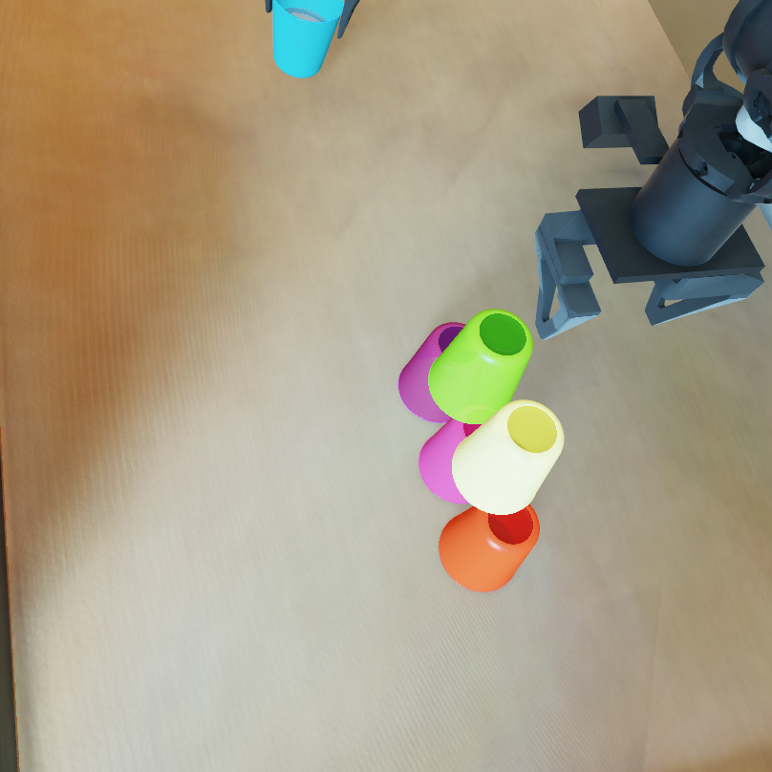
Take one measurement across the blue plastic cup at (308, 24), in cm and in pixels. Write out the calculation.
Physical size ≈ 7.0 cm
Endpoints: (272, 24), (337, 24)
Size in the image = 337 − 272 = 65 px
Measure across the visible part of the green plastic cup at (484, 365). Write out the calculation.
Physical size ≈ 10.2 cm
Endpoints: (445, 412), (523, 322)
Size in the image = √((523 − 445)² + (412 − 322)²) = 119 px
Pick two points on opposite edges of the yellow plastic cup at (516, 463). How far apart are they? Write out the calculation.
Physical size ≈ 6.7 cm
Endpoints: (479, 426), (539, 486)
Size in the image = √((539 − 479)² + (486 − 426)²) = 85 px
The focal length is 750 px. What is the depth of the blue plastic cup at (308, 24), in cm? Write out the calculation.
Depth = focal length × physical size ÷ size in the image = 750 × 7.0 ÷ 65 = 80.8 cm
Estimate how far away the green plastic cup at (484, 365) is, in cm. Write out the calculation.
Depth = focal length × physical size ÷ size in the image = 750 × 10.2 ÷ 119 = 64.3 cm
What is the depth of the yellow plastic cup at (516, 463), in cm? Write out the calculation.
Depth = focal length × physical size ÷ size in the image = 750 × 6.7 ÷ 85 = 59.1 cm
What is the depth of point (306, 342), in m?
0.750
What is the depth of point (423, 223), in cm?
84.8
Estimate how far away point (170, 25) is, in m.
0.898
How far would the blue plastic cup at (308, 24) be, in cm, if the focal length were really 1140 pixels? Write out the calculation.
Depth = focal length × physical size ÷ size in the image = 1140 × 7.0 ÷ 65 = 122.8 cm
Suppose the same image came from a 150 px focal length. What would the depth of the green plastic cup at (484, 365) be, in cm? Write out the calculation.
Depth = focal length × physical size ÷ size in the image = 150 × 10.2 ÷ 119 = 12.9 cm
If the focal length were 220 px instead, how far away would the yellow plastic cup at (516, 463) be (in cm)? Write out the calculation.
Depth = focal length × physical size ÷ size in the image = 220 × 6.7 ÷ 85 = 17.3 cm
